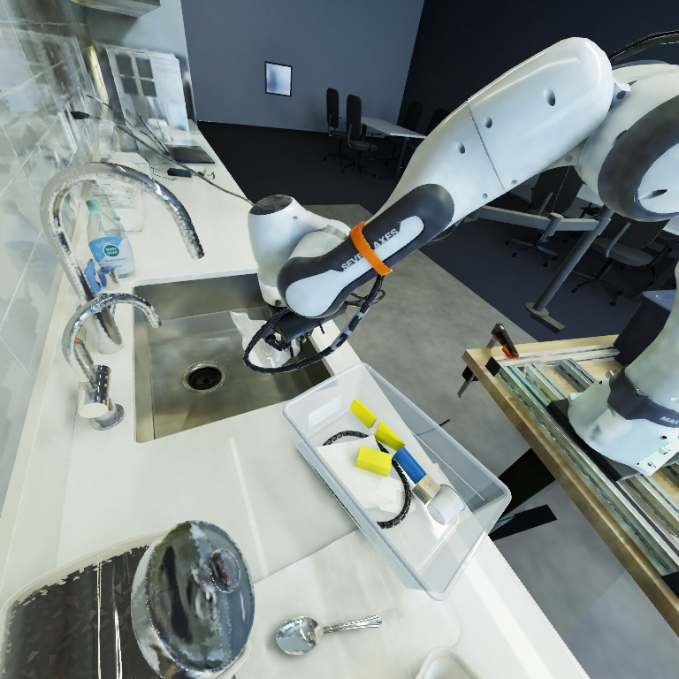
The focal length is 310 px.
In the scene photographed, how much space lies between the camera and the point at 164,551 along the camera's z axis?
281 mm

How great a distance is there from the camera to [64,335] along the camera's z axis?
1.440 ft

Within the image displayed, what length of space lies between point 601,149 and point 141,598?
1.885ft

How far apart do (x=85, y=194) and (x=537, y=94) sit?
1.315 metres

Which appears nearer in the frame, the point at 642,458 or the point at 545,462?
the point at 642,458

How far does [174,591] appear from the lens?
262 mm

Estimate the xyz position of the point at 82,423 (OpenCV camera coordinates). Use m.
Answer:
(-0.464, 0.153, 0.552)

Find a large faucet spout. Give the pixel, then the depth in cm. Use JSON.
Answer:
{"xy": [79, 279], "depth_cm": 57.0}

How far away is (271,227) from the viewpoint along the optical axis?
1.487 ft

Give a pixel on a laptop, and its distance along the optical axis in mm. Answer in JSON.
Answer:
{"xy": [198, 157], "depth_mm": 1840}

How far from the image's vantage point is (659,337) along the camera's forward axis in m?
0.507

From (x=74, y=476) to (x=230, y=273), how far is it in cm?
68.0

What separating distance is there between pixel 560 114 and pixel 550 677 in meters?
0.659

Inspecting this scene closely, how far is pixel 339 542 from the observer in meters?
0.463

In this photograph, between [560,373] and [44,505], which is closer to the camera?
[44,505]

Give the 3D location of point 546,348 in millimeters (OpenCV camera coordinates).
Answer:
(622, 28, 915)

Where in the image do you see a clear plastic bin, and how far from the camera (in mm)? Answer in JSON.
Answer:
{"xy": [429, 569], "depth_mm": 452}

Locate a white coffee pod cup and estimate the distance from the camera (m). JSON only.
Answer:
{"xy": [446, 497], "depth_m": 0.501}

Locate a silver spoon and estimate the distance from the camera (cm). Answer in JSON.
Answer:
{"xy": [295, 633], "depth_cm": 38.6}

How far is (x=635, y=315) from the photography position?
0.845 m

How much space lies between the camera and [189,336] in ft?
3.219

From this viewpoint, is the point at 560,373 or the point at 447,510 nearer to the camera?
the point at 447,510
